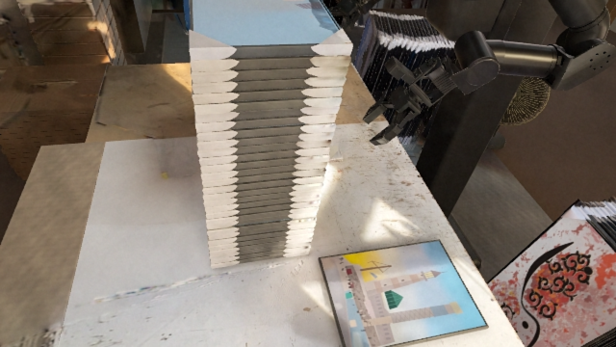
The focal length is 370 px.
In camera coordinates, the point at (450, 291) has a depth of 915 mm.
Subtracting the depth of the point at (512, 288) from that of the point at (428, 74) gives -482 mm.
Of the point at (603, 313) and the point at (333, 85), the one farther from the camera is the point at (603, 313).
